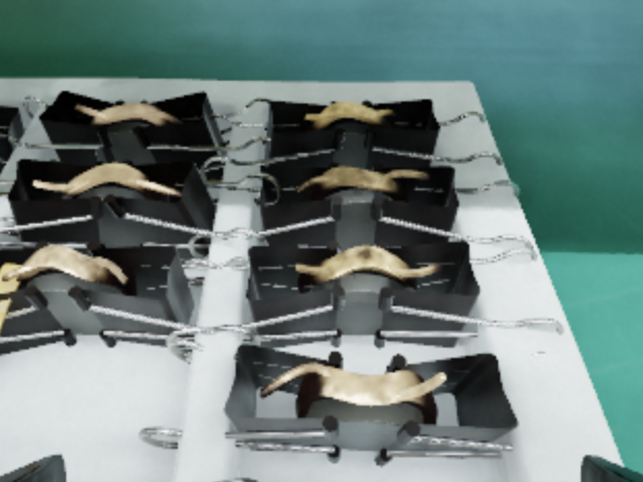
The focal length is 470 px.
How much distance separates the camera from pixel [247, 87]?
(A) 0.378 metres
(B) 0.604 metres
(C) 0.237 metres
(C) 0.237 metres
distance camera pixel [127, 34]
(A) 1.202 metres
(B) 0.637 metres
(C) 0.179 metres
(D) 0.338 metres
(D) 0.338 metres
I'd like the distance from the camera to pixel [222, 431].
(A) 0.075 metres
(B) 0.302 metres
(C) 0.607 metres
(D) 0.151 metres
(D) 0.151 metres
how far apart pixel [247, 87] and pixel [478, 340]
(A) 0.110 metres
(B) 0.161 metres
(C) 0.075 metres
(D) 0.236 metres
(B) 0.161 metres
